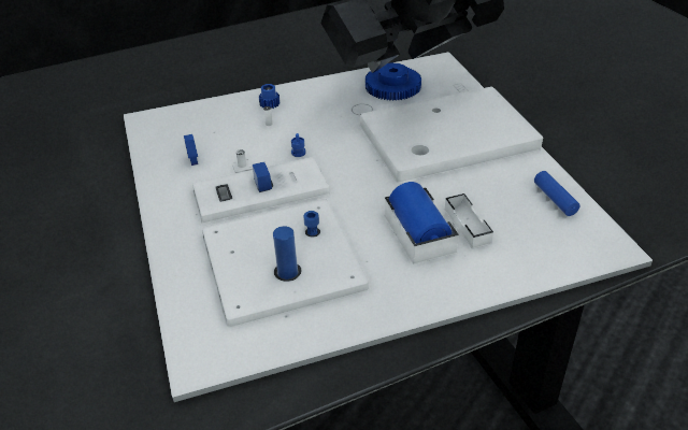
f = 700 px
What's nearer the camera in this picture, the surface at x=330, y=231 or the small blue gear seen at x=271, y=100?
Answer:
The surface at x=330, y=231
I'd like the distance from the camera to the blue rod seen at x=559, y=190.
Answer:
Around 60.8 centimetres
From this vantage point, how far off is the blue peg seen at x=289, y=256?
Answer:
Around 53.1 centimetres
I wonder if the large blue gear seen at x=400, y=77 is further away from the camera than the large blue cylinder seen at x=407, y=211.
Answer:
Yes
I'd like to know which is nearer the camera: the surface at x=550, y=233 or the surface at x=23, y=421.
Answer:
The surface at x=23, y=421
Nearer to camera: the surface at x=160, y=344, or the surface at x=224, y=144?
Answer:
The surface at x=160, y=344
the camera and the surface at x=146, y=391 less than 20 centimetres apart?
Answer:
No
